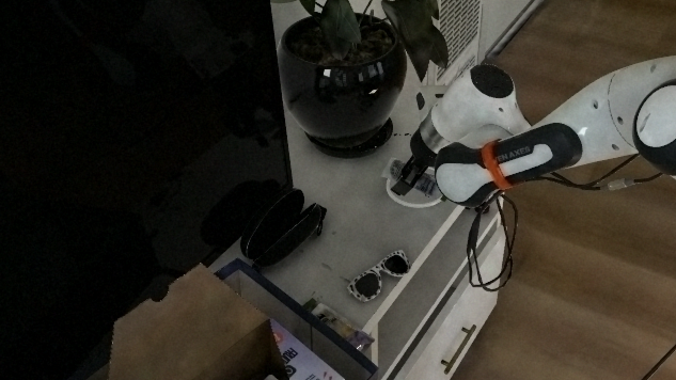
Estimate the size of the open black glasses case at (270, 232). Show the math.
True span ~ 15.7 cm
Edges: (241, 252), (316, 202)
Apparent span = sqrt((316 - 241)**2 + (252 - 202)**2) = 90 px
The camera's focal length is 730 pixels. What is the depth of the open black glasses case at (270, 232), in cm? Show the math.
Distance = focal length * true span / apparent span = 730 * 15.7 / 90 = 127.3 cm
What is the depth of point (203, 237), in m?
1.119
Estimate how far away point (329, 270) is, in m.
1.201
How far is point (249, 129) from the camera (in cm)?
114.7
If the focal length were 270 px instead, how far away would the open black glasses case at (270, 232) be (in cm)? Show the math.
Distance = focal length * true span / apparent span = 270 * 15.7 / 90 = 47.1 cm
